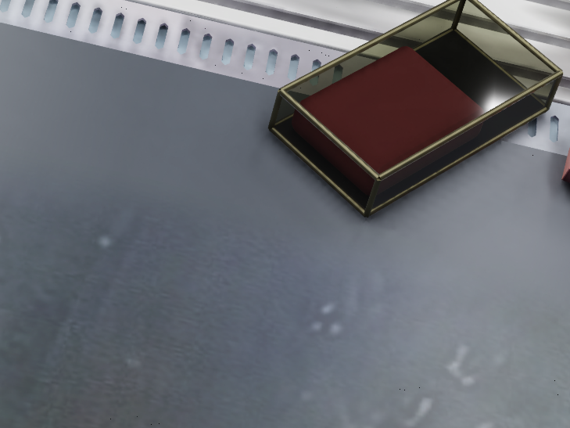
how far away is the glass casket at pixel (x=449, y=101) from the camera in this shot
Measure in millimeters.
1050 millimeters.
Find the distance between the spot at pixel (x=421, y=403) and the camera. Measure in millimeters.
956 millimeters.
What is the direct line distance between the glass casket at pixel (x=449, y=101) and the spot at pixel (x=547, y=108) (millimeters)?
69 millimeters.
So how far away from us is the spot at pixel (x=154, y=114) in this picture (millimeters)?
1043 millimeters.
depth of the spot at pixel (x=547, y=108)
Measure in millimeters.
1095 millimeters.
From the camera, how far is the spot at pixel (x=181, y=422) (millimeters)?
924 millimeters.
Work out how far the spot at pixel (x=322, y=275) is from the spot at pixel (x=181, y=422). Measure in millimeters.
110 millimeters.
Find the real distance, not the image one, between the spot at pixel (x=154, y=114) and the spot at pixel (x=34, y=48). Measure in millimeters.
68 millimeters.
